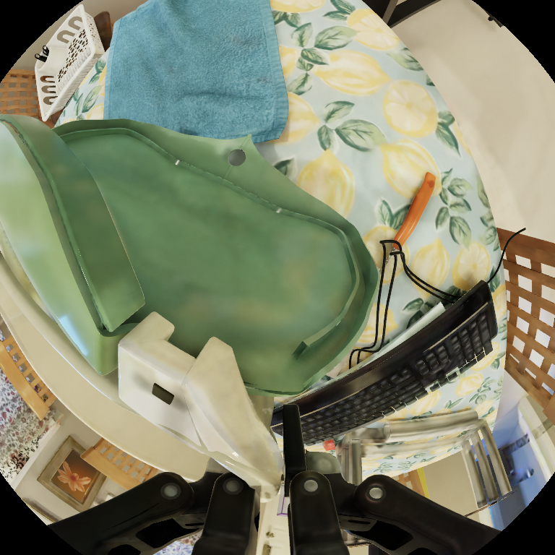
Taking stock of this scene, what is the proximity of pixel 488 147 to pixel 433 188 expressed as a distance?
1116 millimetres

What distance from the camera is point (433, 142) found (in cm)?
20.5

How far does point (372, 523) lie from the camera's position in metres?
0.037

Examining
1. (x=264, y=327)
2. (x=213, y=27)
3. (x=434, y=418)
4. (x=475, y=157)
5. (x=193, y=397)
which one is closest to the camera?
(x=193, y=397)

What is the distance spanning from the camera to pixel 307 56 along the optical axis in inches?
7.36

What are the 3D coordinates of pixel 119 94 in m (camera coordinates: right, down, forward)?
(-0.238, -0.276, 0.216)

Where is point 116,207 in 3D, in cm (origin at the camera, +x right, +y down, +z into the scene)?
(-8.6, -3.8, 10.0)

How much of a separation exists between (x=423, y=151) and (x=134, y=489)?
0.350 meters

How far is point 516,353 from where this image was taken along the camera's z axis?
0.322m

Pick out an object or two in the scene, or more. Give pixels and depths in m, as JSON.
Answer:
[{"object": "chair", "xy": [102, 466], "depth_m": 0.612}, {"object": "black keyboard", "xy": [418, 355], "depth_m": 0.282}]

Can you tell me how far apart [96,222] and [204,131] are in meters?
0.277

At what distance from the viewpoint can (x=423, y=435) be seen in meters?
0.352

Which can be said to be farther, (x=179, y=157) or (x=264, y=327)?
(x=179, y=157)

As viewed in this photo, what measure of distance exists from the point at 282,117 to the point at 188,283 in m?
0.237

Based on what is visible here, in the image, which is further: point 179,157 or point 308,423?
point 308,423

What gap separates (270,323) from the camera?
7.4 cm

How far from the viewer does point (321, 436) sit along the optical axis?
39.6cm

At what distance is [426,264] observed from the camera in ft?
0.875
